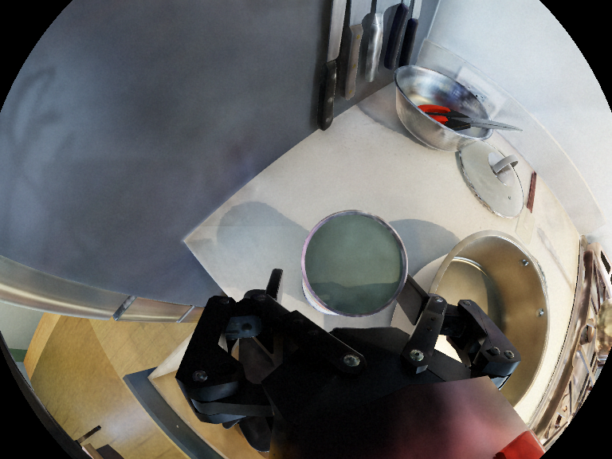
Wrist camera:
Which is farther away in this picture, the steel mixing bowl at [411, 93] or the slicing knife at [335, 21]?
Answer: steel mixing bowl
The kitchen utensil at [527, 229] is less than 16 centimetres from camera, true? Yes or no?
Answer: no
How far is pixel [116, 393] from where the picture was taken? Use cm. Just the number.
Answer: 81.4
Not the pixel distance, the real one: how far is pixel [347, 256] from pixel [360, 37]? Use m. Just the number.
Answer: 0.248
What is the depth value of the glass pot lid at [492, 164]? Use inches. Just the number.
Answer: 11.4
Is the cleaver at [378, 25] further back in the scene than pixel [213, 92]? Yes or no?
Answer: yes
